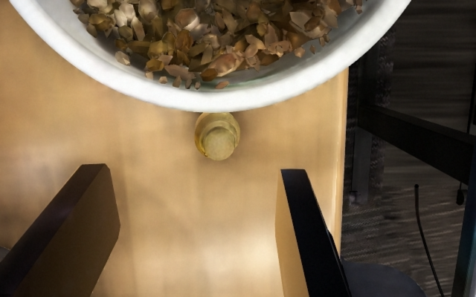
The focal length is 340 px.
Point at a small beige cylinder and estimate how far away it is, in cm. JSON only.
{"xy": [216, 135], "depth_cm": 9.2}
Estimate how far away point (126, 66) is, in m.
0.066
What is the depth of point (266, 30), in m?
0.067
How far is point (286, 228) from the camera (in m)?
0.068
